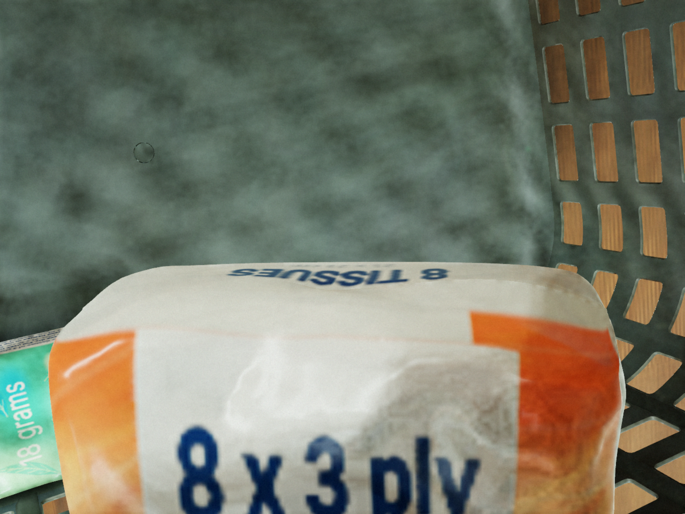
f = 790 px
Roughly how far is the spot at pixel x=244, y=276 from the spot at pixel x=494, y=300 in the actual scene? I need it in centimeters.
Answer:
2.4
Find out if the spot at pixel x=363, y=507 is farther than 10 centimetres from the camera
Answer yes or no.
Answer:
no
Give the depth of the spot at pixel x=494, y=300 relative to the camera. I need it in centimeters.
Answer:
7.5
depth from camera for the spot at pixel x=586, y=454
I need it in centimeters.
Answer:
6.9
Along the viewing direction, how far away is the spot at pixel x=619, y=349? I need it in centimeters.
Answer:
45.7
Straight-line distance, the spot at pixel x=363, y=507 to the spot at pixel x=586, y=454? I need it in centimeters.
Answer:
2.0
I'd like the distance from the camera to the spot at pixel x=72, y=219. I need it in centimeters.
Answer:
30.1
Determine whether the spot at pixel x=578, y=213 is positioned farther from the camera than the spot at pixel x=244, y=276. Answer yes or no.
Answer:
yes
